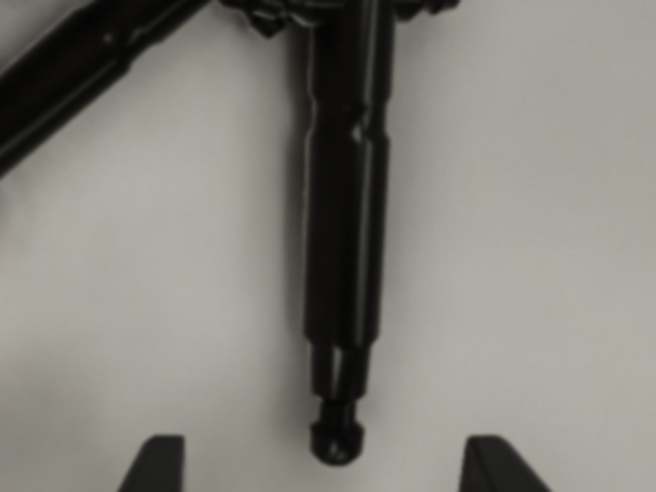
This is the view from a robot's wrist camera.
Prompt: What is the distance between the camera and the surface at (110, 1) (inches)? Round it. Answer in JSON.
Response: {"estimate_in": 5}

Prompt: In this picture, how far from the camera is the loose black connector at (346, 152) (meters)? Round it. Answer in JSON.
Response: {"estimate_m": 0.14}

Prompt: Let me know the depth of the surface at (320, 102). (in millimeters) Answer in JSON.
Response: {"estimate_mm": 136}

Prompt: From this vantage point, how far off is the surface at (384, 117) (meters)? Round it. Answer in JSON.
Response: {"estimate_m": 0.14}

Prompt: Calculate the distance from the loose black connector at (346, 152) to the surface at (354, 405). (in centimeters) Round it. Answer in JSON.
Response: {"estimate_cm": 3}

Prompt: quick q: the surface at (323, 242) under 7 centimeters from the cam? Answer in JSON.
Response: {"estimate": false}

